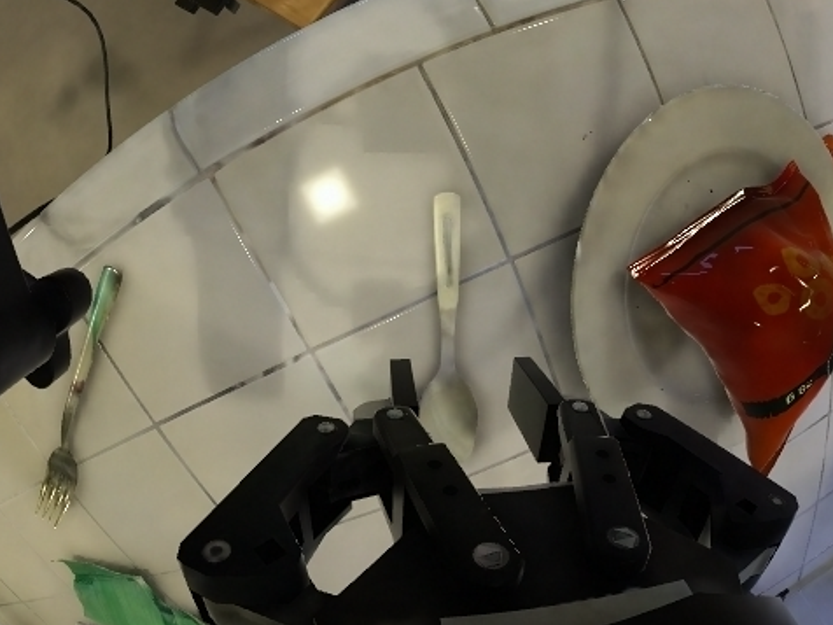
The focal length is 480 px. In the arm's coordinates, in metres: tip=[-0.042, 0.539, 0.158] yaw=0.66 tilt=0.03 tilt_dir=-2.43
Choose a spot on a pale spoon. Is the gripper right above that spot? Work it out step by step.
Pale spoon: pixel (436, 403)
Spot straight below the gripper: (442, 321)
Error right in the image ~ -0.001 m
Error up in the image ~ -0.046 m
Image right, in the arm's axes = (cos(yaw), sin(yaw)) = (cos(0.66), sin(0.66)) = (0.790, 0.613)
Image up, in the arm's axes = (-sin(yaw), cos(yaw)) = (-0.613, 0.790)
Move = error right * image right + error up * image up = -0.001 * (0.790, 0.613) + (-0.046) * (-0.613, 0.790) = (0.027, -0.037) m
Target = tip + move = (-0.042, 0.539) + (0.027, -0.037) = (-0.015, 0.502) m
Length of the move = sqrt(0.027**2 + (-0.037)**2) = 0.046 m
Lined up (within 0.02 m)? 0.046 >= 0.02, so no
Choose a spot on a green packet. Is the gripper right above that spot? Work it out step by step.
Green packet: pixel (116, 596)
Spot straight below the gripper: (442, 321)
Error right in the image ~ -0.252 m
Error up in the image ~ -0.233 m
Image right, in the arm's axes = (cos(yaw), sin(yaw)) = (cos(0.66), sin(0.66)) = (0.790, 0.613)
Image up, in the arm's axes = (-sin(yaw), cos(yaw)) = (-0.613, 0.790)
Move = error right * image right + error up * image up = -0.252 * (0.790, 0.613) + (-0.233) * (-0.613, 0.790) = (-0.056, -0.339) m
Target = tip + move = (-0.042, 0.539) + (-0.056, -0.339) = (-0.098, 0.200) m
Length of the move = sqrt((-0.056)**2 + (-0.339)**2) = 0.344 m
Lined up (within 0.02 m)? 0.344 >= 0.02, so no
